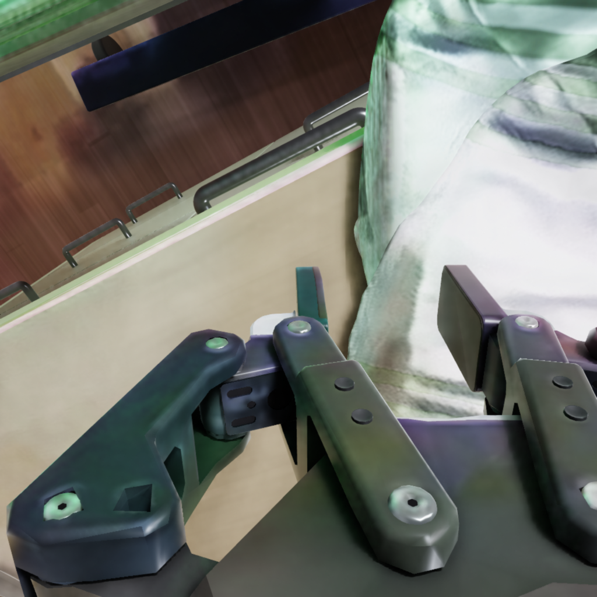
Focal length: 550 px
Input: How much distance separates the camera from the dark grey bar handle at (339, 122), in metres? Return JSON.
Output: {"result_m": 0.28}
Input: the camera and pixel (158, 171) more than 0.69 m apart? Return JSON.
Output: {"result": true}
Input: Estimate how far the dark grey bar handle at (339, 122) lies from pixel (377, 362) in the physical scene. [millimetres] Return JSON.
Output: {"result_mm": 137}
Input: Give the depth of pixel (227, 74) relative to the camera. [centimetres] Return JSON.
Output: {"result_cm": 105}
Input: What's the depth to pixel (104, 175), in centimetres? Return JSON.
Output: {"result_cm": 117}
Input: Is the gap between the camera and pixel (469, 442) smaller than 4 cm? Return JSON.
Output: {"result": false}
